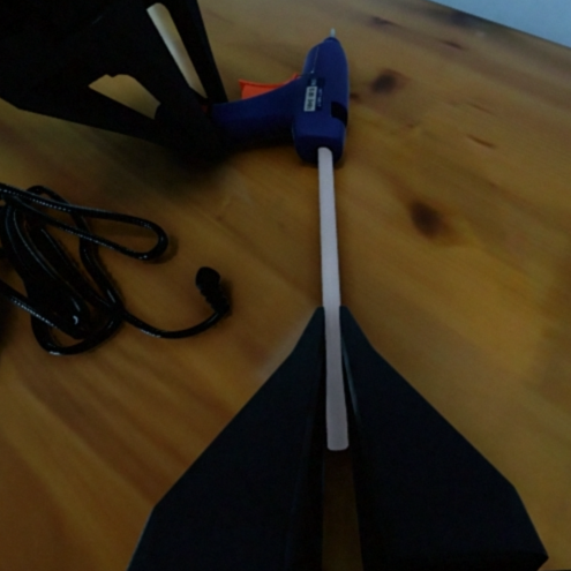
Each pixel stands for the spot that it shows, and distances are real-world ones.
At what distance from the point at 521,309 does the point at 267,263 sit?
0.123 metres

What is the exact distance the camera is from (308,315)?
12.5 cm

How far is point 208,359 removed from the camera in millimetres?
130

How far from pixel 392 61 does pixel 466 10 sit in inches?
4.13

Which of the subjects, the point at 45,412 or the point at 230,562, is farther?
the point at 45,412

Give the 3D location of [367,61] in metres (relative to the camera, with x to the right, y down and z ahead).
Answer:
(0.065, -0.174, 0.168)

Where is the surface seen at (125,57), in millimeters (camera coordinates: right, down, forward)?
(-51, -79, 91)

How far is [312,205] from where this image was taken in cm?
14.1

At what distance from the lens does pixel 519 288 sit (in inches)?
4.21

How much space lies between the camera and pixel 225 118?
142mm

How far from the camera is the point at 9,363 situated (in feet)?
0.483

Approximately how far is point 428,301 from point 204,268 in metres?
0.101

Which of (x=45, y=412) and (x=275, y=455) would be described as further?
(x=45, y=412)

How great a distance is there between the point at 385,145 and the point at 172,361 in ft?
0.526

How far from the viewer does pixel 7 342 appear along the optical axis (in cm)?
15.1

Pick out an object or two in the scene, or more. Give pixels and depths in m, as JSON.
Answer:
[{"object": "blue glue gun", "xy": [315, 119], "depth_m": 0.127}]

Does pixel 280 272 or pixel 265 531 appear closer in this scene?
pixel 265 531

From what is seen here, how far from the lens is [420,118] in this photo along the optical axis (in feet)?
0.475
